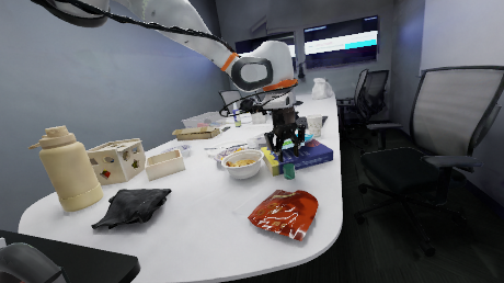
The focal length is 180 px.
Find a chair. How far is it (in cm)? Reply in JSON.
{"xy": [438, 103], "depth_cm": 118.0}
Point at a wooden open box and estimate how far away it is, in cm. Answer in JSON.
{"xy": [168, 163], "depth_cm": 72.0}
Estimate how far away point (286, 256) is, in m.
0.336
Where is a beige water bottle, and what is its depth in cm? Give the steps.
Position in the image: (75, 193)
Opposite edges: (58, 144), (86, 207)
Size in the image = √((86 - 58)² + (207 - 144)²) = 69 px
True size ≈ 20.8 cm
Depth = focal length · true size / size in the image = 180 · 20.8 / 69 = 54.3 cm
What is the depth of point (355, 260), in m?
1.059
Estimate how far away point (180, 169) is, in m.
0.747
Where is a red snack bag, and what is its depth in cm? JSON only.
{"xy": [278, 205], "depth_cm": 42.4}
